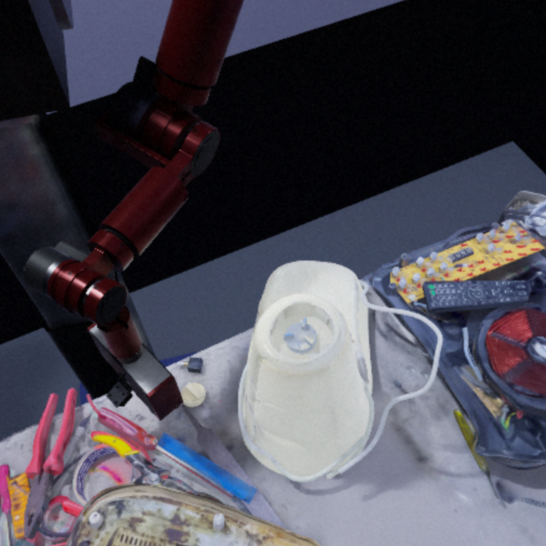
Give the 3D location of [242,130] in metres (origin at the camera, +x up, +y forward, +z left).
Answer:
(0.627, 2.840, 0.133)

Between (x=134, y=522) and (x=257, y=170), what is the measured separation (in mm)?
1970

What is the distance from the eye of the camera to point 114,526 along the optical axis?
34.96 inches

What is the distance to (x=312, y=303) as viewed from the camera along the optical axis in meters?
0.86

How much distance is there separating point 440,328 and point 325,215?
4.919 feet

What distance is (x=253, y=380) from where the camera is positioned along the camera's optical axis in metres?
0.88

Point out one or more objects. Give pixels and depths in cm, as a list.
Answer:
- yellow circuit board (505, 247): 114.2 cm
- yellow-orange ribbed block (15, 488): 98.1 cm
- stained appliance bottom plate (138, 537): 88.4 cm

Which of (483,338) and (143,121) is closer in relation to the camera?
(143,121)

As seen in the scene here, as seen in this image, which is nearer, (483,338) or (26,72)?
(26,72)

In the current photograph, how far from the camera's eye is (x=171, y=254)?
8.087ft

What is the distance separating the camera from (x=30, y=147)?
3.216 feet

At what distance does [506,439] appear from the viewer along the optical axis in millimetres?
970

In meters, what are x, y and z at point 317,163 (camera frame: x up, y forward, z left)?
(0.458, 2.706, -0.187)

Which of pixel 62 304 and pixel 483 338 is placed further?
pixel 483 338

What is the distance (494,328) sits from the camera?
1.04 metres

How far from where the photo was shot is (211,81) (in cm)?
86.5

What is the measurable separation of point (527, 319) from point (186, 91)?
65.0 cm

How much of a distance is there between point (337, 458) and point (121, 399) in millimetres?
334
